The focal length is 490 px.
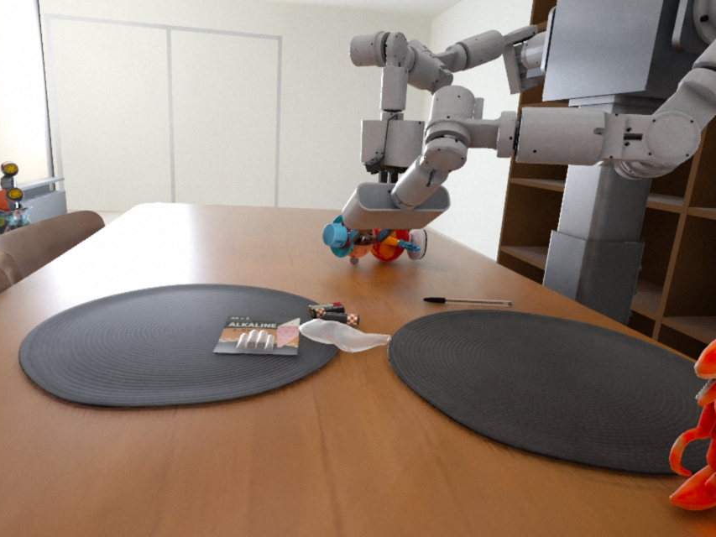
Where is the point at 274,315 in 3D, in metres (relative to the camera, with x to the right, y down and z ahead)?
(-0.120, 0.067, 0.705)

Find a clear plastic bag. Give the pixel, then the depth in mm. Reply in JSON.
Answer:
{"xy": [311, 329], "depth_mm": 638}

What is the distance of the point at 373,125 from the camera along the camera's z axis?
1.01m

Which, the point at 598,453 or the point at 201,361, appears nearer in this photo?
the point at 598,453

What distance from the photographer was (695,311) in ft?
6.12

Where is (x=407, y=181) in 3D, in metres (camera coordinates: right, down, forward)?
(0.072, -0.128, 0.729)

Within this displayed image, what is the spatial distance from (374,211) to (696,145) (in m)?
0.42

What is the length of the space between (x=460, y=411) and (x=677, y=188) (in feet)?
7.21

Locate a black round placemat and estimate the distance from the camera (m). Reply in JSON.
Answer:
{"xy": [566, 377], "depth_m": 0.575}

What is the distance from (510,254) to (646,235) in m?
0.69

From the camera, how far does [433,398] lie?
502 millimetres

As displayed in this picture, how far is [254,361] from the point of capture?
557 mm

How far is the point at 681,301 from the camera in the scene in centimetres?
183.8

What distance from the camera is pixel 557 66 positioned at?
110.3 centimetres

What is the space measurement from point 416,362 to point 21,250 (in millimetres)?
905

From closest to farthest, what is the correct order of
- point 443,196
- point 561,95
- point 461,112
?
point 461,112, point 443,196, point 561,95

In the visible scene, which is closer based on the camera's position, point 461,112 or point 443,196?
point 461,112

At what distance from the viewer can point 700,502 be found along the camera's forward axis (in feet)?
1.20

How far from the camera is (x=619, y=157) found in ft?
2.06

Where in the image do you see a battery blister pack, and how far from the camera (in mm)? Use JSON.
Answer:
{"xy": [275, 330], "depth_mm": 642}
